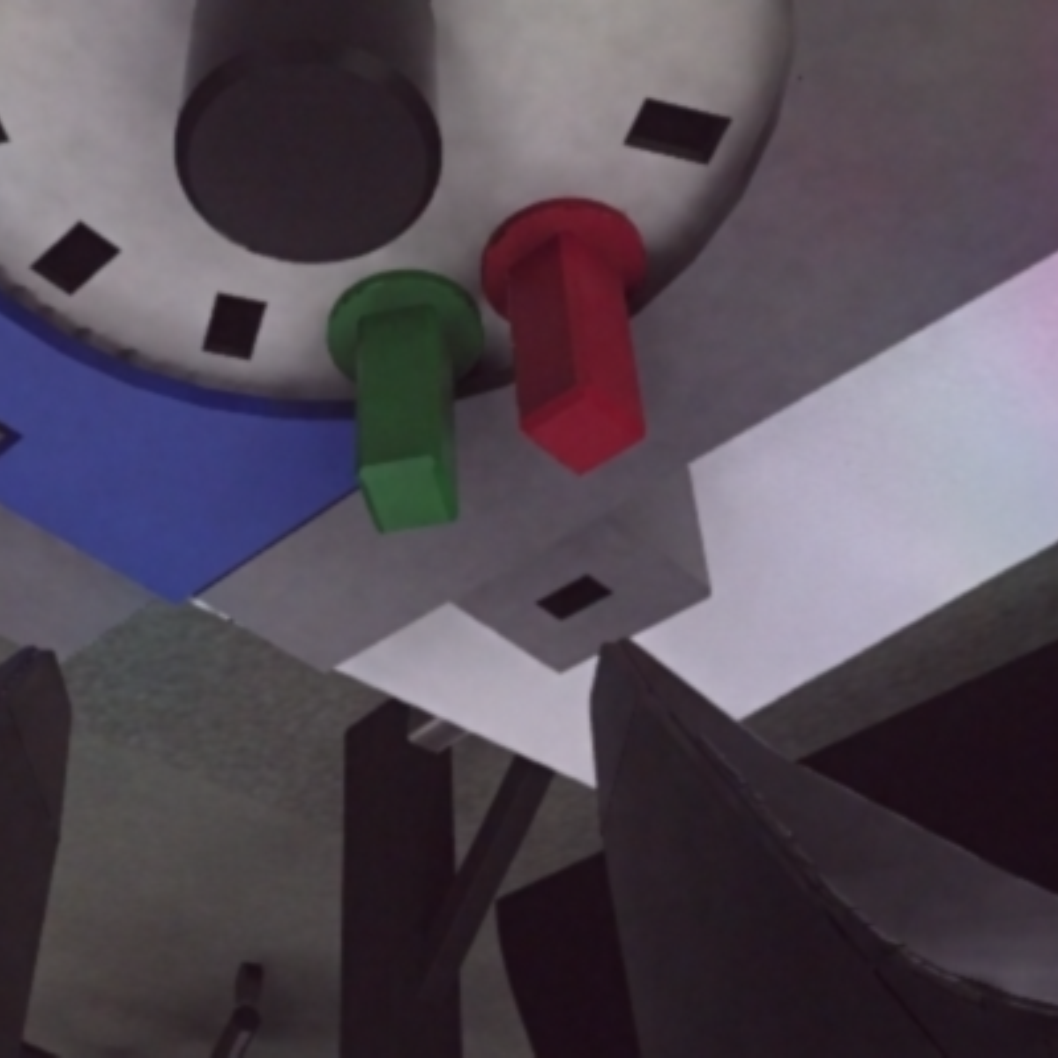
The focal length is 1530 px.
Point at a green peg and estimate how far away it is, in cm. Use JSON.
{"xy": [413, 461], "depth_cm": 22.1}
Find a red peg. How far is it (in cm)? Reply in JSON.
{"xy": [580, 400], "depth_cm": 20.9}
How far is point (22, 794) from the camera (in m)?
0.133
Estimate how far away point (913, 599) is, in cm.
36.1
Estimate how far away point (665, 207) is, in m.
0.231
